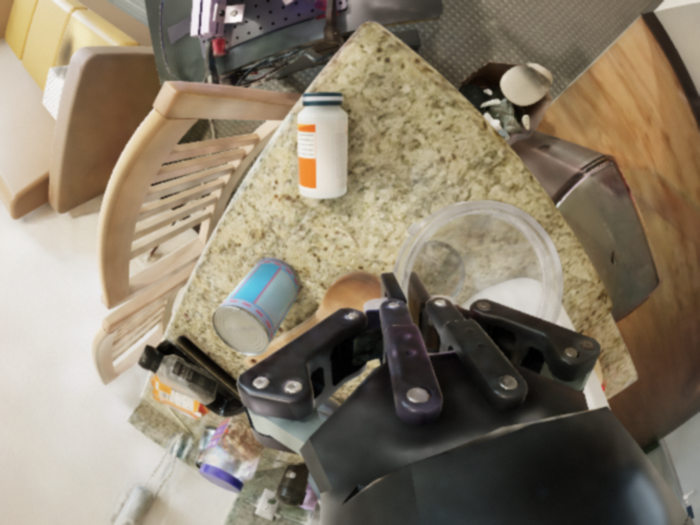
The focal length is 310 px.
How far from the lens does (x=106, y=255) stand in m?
0.39

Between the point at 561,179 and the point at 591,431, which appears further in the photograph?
the point at 561,179

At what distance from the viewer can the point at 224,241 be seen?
1.341ft

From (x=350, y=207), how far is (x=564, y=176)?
1.851 feet

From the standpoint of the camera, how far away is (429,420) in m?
0.07

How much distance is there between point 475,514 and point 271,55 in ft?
2.06

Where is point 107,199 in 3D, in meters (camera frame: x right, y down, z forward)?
(-0.335, -0.087, 0.326)

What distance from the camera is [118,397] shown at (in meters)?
0.77

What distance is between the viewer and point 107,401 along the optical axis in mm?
734

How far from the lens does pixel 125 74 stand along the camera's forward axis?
762 mm

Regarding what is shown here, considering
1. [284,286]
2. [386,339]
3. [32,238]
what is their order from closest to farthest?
[386,339], [284,286], [32,238]

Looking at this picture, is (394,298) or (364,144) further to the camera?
(364,144)

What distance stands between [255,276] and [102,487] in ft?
3.12

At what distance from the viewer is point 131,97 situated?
89.0 centimetres

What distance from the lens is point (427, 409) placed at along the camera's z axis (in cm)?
6.6

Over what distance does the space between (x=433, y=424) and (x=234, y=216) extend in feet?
1.24

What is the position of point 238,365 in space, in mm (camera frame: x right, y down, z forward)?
(-217, 202, 552)
